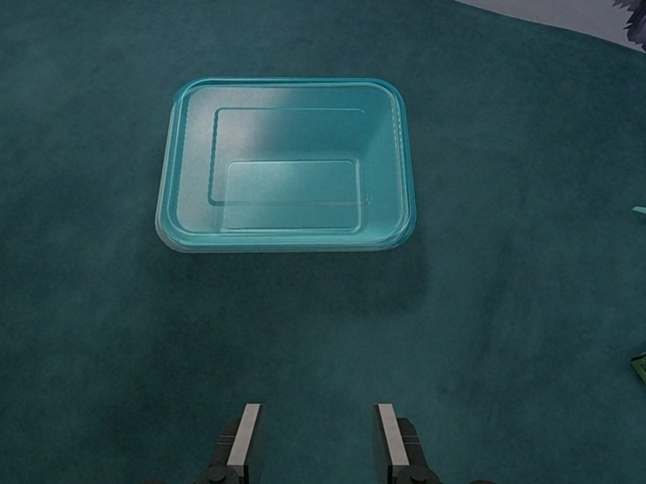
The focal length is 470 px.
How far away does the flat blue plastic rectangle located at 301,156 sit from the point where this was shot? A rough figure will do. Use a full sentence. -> From where the picture was taken, the flat blue plastic rectangle located at 301,156 is about 0.27 m away.
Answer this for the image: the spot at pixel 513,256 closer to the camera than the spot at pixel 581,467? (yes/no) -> No
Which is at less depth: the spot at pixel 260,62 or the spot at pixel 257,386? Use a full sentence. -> In the depth comparison of the spot at pixel 260,62 and the spot at pixel 257,386, the closer one is the spot at pixel 257,386.
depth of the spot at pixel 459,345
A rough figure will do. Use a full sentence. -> The spot at pixel 459,345 has a depth from the camera of 0.28 m.
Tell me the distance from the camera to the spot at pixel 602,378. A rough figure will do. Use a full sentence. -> The spot at pixel 602,378 lies at roughly 0.27 m from the camera.
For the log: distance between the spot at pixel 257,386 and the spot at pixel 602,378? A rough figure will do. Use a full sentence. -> A string stretched from the spot at pixel 257,386 to the spot at pixel 602,378 would measure 0.20 m.
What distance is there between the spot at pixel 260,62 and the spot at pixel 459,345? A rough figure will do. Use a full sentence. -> The Euclidean distance from the spot at pixel 260,62 to the spot at pixel 459,345 measures 0.26 m.
